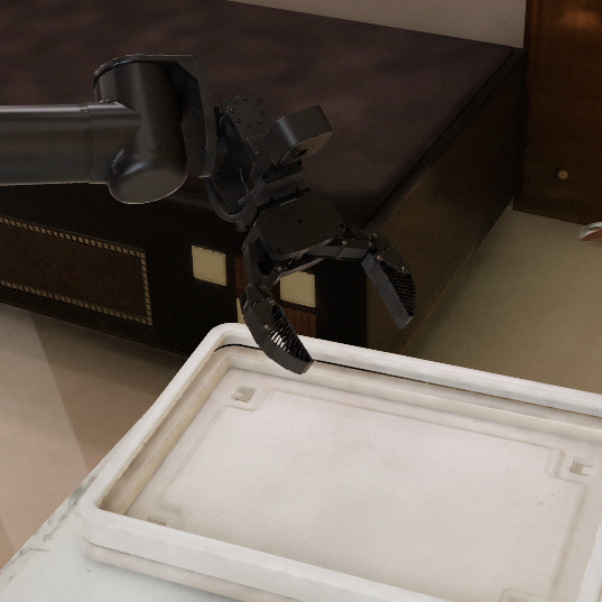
Q: How far apart, point to point, are the point at (247, 122) and the point at (399, 557)? Measure in centimetres.
A: ~44 centimeters
Q: How far apart, point to point, are the point at (118, 513) and the point at (354, 194)? Measure in centimetres.
A: ~122 centimeters
Q: How far apart, point to point, are the point at (344, 223) and the point at (445, 598)? Measure in centimetres.
A: ~36 centimeters
Q: Could you estimate how far the point at (327, 580) is from the camera? Measure in centimetres.
A: ~120 centimeters
